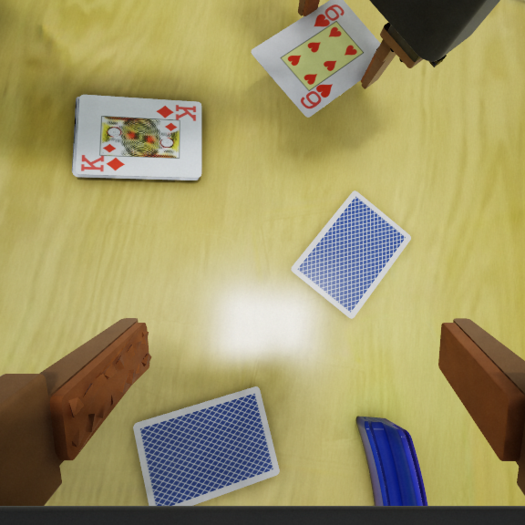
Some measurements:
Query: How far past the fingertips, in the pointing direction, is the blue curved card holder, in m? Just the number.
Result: 0.144
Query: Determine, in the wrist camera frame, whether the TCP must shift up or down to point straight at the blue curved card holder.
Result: down
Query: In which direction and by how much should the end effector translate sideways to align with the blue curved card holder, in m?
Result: 0.061 right
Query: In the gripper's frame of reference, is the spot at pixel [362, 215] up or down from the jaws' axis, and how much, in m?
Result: 0.008 up
